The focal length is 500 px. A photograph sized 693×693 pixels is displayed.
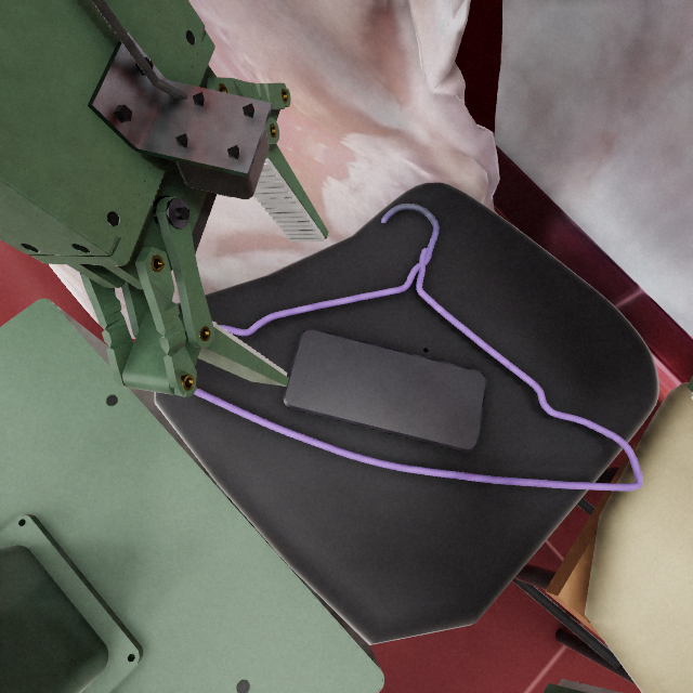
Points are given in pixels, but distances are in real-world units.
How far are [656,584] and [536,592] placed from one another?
27.6 cm

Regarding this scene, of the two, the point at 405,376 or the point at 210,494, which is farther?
the point at 210,494

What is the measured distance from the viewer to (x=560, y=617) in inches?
25.61

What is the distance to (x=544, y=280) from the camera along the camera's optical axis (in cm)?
46.5

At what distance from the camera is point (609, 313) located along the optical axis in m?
0.46

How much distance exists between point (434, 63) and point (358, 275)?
0.664 feet

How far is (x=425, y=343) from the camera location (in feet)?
1.42

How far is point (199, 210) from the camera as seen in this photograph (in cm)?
19.2

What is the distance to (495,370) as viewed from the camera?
0.43m

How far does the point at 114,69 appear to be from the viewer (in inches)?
5.54

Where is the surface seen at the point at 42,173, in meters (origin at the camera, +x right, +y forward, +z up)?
(-0.077, 0.127, 0.044)

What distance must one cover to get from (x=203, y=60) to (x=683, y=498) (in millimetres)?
487

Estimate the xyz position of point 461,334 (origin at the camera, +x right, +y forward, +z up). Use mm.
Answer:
(101, 439, 11)

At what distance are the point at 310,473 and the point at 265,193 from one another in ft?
0.75

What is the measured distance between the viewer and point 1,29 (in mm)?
115

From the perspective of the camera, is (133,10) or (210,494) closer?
(133,10)

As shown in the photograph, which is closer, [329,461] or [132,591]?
[329,461]
